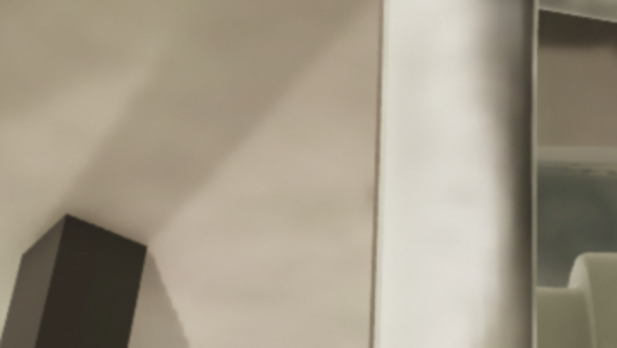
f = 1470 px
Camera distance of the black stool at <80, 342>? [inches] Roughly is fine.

Maybe 14 inches.

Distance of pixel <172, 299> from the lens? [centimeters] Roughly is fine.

The depth is 41 centimeters.

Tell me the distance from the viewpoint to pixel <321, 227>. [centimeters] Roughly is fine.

38 centimeters.

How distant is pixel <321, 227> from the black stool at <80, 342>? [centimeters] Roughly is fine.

Approximately 7 centimeters.

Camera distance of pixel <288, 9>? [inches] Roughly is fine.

12 inches or so.

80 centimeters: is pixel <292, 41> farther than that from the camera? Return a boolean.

false

